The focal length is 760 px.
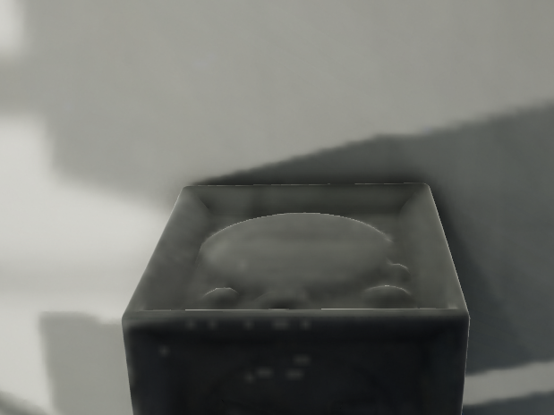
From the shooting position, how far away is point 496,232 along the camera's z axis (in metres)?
0.168

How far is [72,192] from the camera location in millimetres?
170

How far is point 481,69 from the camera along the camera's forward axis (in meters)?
0.154

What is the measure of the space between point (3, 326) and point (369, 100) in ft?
0.334

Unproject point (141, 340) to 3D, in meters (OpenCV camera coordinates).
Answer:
(-0.021, 0.021, 0.121)

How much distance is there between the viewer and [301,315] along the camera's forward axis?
4.62 inches

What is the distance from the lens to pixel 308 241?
141mm

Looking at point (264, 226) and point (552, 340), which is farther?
point (552, 340)

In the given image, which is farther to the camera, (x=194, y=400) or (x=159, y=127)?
(x=159, y=127)

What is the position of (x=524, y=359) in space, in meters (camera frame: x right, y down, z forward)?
(0.060, 0.037, 0.182)

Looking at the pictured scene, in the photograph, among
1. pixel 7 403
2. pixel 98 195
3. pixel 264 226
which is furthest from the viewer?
pixel 7 403

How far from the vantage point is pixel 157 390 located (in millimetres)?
126

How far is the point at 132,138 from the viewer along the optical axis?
0.164 meters

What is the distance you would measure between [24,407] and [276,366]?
97 mm

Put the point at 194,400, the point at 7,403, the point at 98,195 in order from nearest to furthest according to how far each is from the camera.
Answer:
1. the point at 194,400
2. the point at 98,195
3. the point at 7,403

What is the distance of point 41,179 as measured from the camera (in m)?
0.169

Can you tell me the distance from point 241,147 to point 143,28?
0.031 m

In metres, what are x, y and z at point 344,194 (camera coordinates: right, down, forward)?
(0.014, -0.003, 0.162)

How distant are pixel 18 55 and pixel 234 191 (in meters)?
0.051

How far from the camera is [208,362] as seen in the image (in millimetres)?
125

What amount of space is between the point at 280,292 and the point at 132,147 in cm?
5.6

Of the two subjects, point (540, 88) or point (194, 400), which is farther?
point (540, 88)

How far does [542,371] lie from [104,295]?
0.350 ft
